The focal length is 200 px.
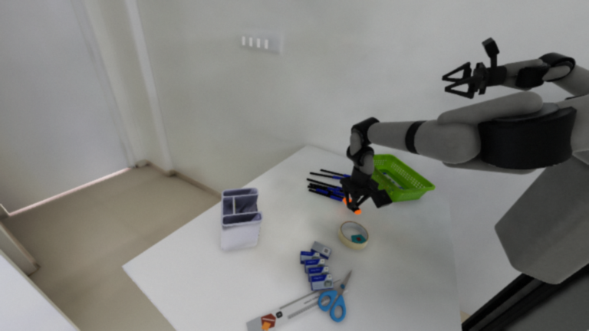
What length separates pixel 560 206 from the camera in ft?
1.432

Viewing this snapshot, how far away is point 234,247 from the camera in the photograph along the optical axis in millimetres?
535

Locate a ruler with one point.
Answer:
(284, 313)

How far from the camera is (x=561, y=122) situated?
0.233 meters

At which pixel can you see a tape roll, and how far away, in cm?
[350, 234], 59.8 cm

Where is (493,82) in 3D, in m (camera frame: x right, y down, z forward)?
(0.599, -0.250, 0.616)

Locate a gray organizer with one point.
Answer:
[241,219]

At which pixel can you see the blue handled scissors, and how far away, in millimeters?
(331, 296), 457 millimeters

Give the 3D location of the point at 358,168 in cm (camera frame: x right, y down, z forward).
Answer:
(18.5, 1.0, 59.3)

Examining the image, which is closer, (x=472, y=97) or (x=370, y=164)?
(x=370, y=164)

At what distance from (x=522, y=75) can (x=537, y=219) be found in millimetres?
393

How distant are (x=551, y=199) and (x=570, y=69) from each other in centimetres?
37.5

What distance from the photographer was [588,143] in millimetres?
241

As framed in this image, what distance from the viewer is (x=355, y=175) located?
1.940 feet

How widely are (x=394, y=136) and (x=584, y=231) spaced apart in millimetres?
421

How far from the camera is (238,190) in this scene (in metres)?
0.600

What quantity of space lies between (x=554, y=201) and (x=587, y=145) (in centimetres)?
32.7

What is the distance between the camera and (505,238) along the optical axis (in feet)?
1.815

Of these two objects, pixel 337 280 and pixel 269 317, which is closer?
pixel 269 317

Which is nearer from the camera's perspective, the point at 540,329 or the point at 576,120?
the point at 576,120

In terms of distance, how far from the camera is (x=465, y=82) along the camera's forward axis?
61.5 cm
